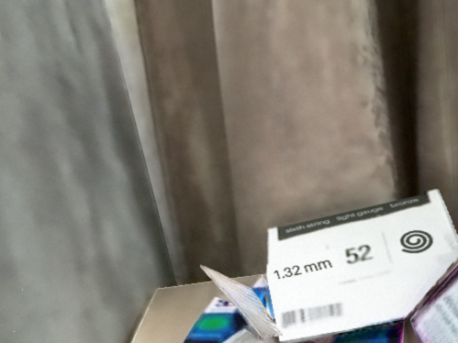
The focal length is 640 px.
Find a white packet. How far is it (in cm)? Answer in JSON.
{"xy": [308, 274], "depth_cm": 34.7}
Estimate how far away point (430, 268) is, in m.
0.32
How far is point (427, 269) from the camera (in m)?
0.32
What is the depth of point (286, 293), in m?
0.34
